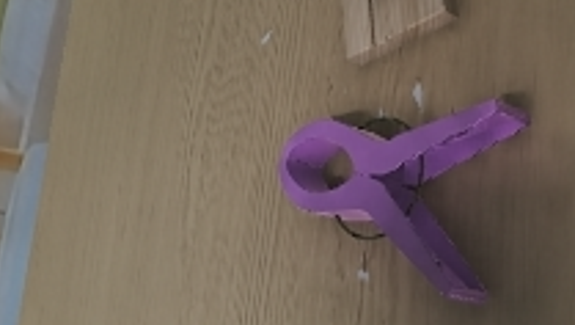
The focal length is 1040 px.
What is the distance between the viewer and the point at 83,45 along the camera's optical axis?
827mm

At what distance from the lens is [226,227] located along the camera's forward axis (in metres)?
0.647

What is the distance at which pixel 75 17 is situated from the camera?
84.6 centimetres

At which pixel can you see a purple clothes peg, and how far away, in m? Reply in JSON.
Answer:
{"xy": [411, 147], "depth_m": 0.508}

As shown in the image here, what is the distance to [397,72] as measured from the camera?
0.568 meters

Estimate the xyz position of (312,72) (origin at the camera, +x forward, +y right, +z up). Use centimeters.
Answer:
(62.1, 1.5, 5.3)

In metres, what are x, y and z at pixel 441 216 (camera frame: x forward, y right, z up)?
(0.522, 0.077, -0.027)

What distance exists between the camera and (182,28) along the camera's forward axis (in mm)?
732

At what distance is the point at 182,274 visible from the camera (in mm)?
669

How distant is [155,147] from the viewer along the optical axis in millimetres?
723

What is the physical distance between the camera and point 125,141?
0.752 m
